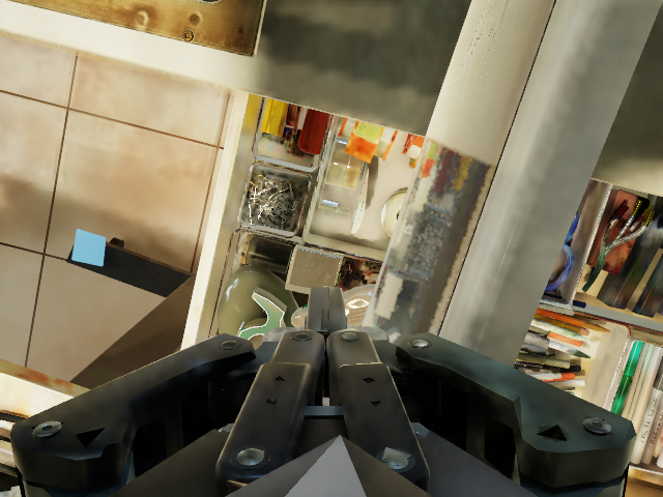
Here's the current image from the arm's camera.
distance camera to the pen near x=532, y=356 = 69.7 centimetres.
estimated depth of the point at x=521, y=71 = 22.7 centimetres.
the point at x=650, y=333 z distance from camera = 72.3 centimetres.
the point at x=603, y=484 camera depth = 12.0 centimetres.
